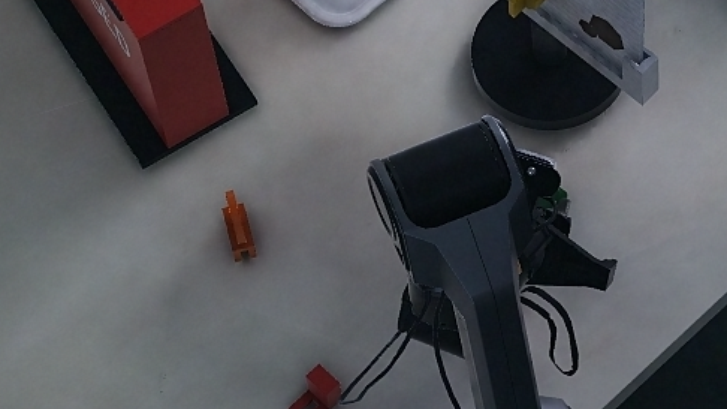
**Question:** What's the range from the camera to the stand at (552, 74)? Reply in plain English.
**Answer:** Looks like 289cm.

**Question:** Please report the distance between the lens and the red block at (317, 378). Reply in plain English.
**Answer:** 277cm.

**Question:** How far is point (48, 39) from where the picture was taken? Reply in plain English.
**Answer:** Point (48, 39) sits about 296cm away.

